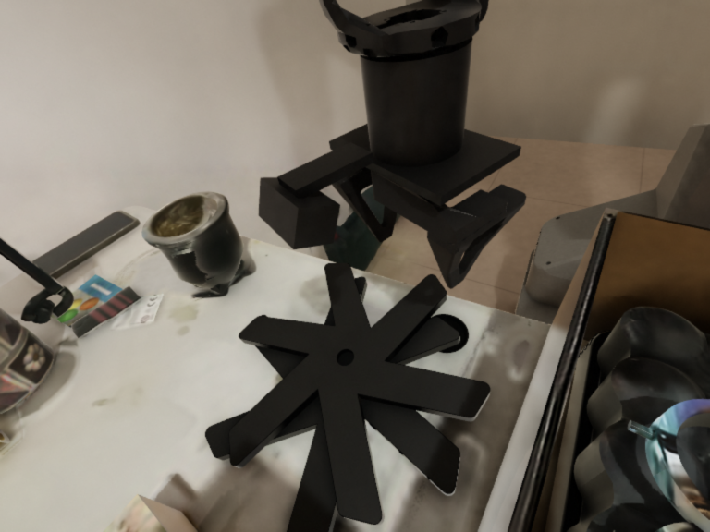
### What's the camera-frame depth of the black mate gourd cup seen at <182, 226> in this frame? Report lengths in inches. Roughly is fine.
Somewhere near 16 inches.

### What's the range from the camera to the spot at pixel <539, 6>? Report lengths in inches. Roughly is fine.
The depth is 60 inches.

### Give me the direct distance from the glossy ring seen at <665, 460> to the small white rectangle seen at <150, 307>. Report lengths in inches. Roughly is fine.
20 inches

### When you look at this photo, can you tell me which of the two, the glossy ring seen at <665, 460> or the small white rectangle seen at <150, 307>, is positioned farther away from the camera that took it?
The small white rectangle, by depth.

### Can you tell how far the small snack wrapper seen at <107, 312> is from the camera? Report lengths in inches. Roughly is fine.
It's about 17 inches away.

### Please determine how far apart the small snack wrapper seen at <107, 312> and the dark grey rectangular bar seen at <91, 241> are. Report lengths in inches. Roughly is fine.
I'd say 8 inches.

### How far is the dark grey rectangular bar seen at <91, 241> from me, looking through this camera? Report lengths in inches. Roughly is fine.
It's about 22 inches away.

